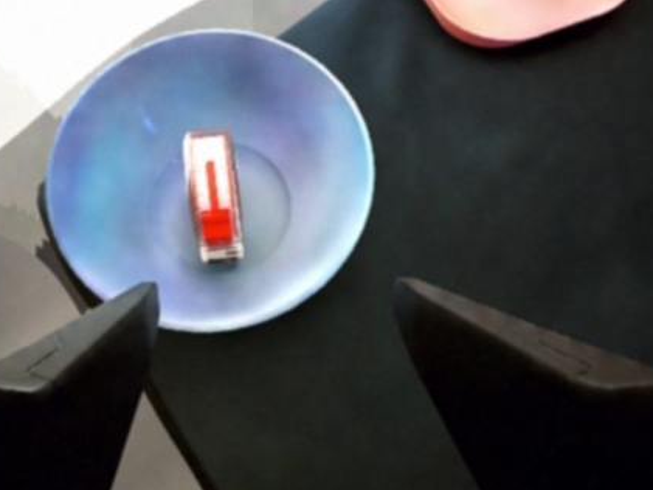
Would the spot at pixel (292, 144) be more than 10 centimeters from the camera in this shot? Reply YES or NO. YES
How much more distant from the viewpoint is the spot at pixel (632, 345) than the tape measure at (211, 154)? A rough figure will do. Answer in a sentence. My estimate is 9 centimeters.
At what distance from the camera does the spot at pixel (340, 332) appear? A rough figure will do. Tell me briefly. 24 centimeters from the camera.
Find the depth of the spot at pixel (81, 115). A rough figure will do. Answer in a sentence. The spot at pixel (81, 115) sits about 18 centimeters away.
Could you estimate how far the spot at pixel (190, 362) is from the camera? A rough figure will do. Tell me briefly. Around 22 centimeters.
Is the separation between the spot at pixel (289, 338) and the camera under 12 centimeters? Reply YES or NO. NO
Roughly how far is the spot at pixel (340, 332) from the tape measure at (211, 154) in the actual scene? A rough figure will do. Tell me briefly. Straight line: 12 centimeters.
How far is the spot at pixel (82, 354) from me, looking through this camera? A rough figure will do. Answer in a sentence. It's about 6 centimeters away.
